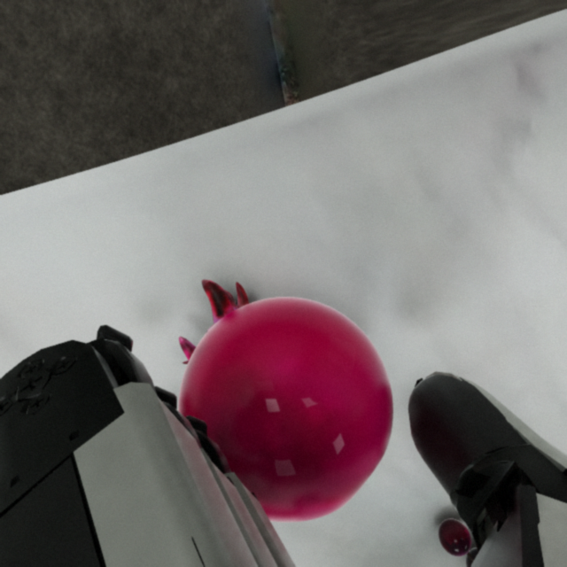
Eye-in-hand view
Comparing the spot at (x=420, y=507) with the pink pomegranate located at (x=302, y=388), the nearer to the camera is the pink pomegranate located at (x=302, y=388).
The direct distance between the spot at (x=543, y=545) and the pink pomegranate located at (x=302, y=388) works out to 5.7 cm.
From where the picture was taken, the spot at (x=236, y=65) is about 76.0 cm away.
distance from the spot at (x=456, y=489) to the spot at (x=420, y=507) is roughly 13.2 cm
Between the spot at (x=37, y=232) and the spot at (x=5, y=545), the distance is 15.0 cm.
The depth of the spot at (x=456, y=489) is 9.6 cm.
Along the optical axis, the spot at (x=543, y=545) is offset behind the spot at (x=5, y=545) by 3.7 cm.
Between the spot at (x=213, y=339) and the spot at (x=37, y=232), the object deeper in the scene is the spot at (x=37, y=232).
